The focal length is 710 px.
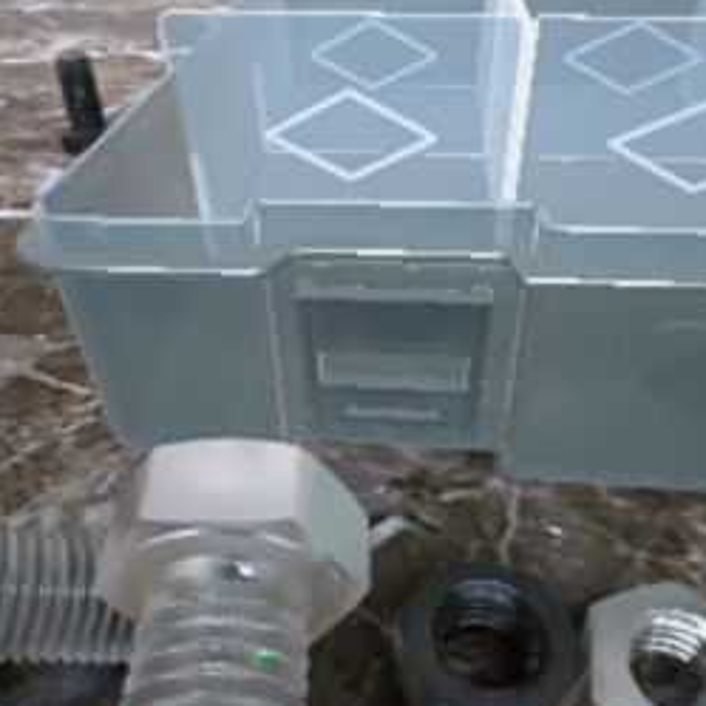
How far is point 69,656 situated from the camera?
0.090 meters

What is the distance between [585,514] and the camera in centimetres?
11.8

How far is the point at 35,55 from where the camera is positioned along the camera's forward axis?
324mm

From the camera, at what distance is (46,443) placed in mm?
132

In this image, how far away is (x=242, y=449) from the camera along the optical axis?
6.8 cm

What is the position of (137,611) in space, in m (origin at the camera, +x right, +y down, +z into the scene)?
(-0.021, 0.025, 0.071)

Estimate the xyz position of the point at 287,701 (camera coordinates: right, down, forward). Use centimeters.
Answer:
(-0.5, 2.8, 6.0)

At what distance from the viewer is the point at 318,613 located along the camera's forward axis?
72mm

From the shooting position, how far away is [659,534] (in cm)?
11.5

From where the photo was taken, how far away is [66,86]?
218 millimetres
